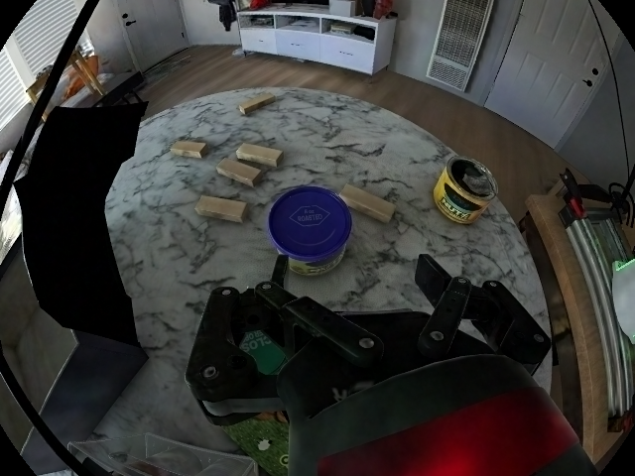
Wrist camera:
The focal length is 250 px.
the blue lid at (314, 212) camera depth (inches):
10.3
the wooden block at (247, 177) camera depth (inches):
13.9
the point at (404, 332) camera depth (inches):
3.5
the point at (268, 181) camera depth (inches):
14.5
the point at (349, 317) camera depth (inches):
3.9
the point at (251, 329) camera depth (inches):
4.4
